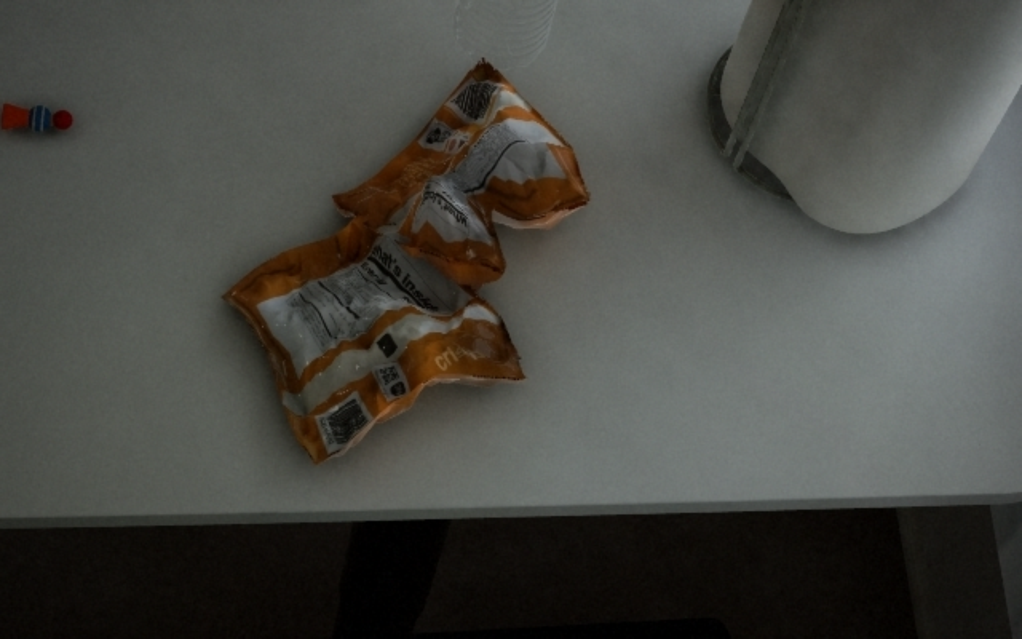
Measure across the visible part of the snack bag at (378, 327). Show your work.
Real size ≈ 13.1 cm
Edge pixels: (274, 379), (467, 284)
Apparent size = √((467 − 274)² + (379 − 284)²) = 215 px
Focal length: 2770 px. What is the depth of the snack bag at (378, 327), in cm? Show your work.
Depth = focal length × real size / apparent size = 2770 × 13.1 / 215 = 168.8 cm
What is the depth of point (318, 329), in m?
1.629
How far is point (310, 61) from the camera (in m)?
1.741
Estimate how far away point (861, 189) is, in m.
1.673
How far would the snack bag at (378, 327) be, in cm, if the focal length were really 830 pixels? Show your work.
Depth = focal length × real size / apparent size = 830 × 13.1 / 215 = 50.6 cm
